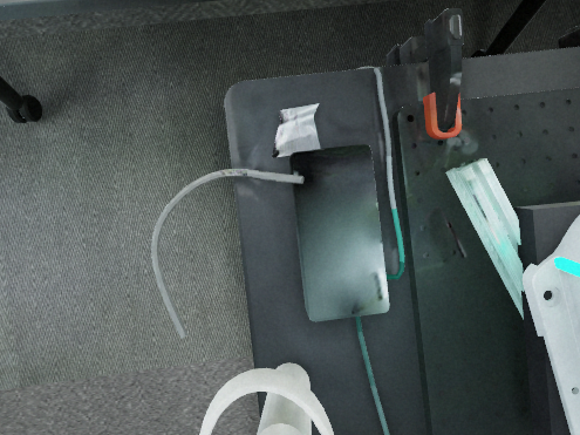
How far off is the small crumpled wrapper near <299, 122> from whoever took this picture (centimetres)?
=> 30.3
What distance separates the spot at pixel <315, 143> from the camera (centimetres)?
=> 31.1
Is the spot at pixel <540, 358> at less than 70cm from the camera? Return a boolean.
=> True
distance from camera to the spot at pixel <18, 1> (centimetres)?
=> 29.2
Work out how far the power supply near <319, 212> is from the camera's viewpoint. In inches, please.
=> 11.7
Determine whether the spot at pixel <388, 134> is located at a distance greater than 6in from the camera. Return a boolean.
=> True
